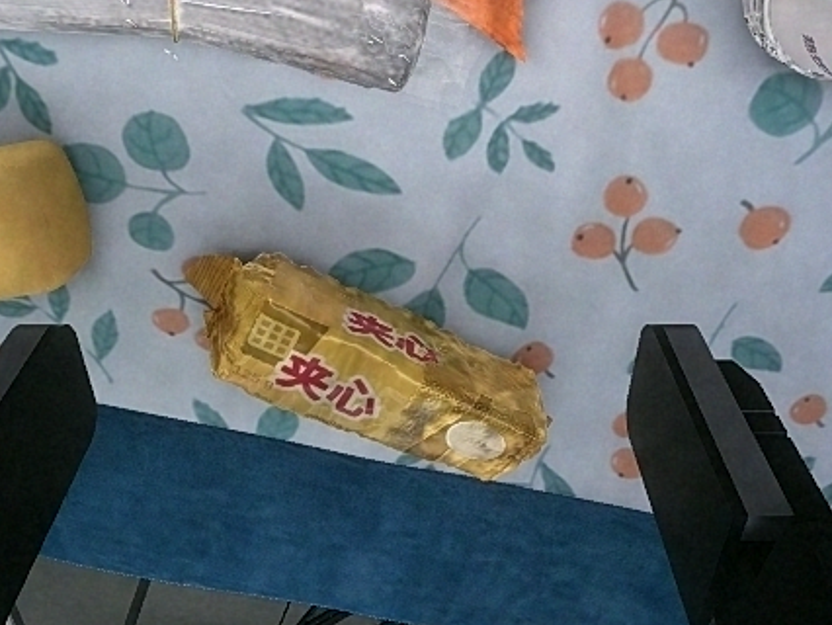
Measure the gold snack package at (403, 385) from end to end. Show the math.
Real size ~ 17.9 cm
Opposite edges: (199, 294), (540, 446)
Apparent size = sqrt((540 - 199)**2 + (446 - 294)**2) = 373 px
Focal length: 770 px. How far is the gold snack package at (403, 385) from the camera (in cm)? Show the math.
Depth = focal length * real size / apparent size = 770 * 17.9 / 373 = 37.0 cm
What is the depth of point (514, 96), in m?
0.343
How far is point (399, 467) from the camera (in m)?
0.460
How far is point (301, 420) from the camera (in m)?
0.439
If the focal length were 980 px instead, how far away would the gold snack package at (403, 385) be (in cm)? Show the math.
Depth = focal length * real size / apparent size = 980 * 17.9 / 373 = 47.0 cm
